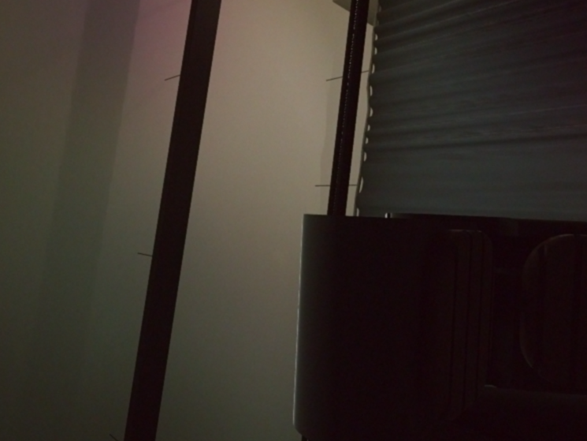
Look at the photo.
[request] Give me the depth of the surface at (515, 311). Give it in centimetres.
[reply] Roughly 6.3 cm from the viewpoint.
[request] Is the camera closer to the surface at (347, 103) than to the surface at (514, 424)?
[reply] nope
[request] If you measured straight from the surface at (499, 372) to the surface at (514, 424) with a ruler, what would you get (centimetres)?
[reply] Estimated: 0.6 cm.
